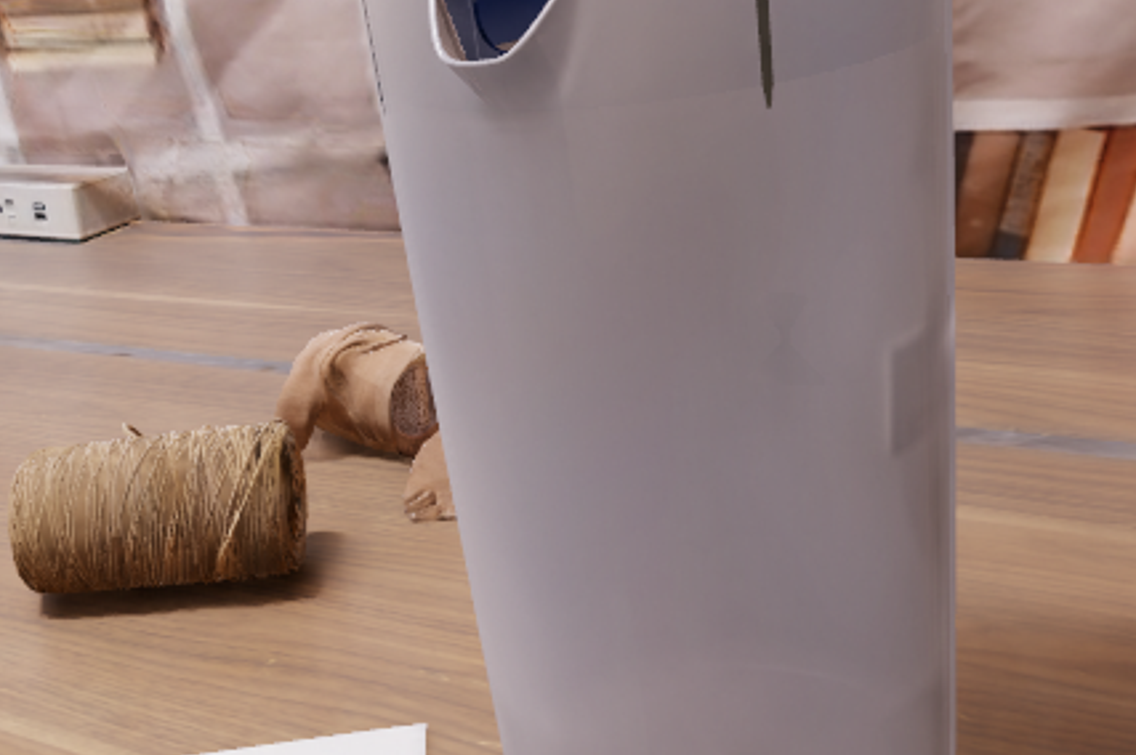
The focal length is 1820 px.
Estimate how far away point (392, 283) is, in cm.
116.3
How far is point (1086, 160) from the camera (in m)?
1.003
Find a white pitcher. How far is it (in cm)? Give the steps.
Location: (732, 522)
Edge pixels: (439, 428), (954, 363)
Apparent span = √((954 − 439)² + (428 − 363)²) = 519 px
Physical span ≈ 13.8 cm
Depth = focal length × physical span ÷ apparent span = 1820 × 13.8 ÷ 519 = 48.4 cm
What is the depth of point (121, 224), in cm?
142.8
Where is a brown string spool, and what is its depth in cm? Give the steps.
Location: (121, 527)
Edge pixels: (8, 514), (305, 493)
Apparent span = √((305 − 8)² + (514 − 493)²) = 298 px
Physical span ≈ 12.0 cm
Depth = focal length × physical span ÷ apparent span = 1820 × 12.0 ÷ 298 = 73.3 cm
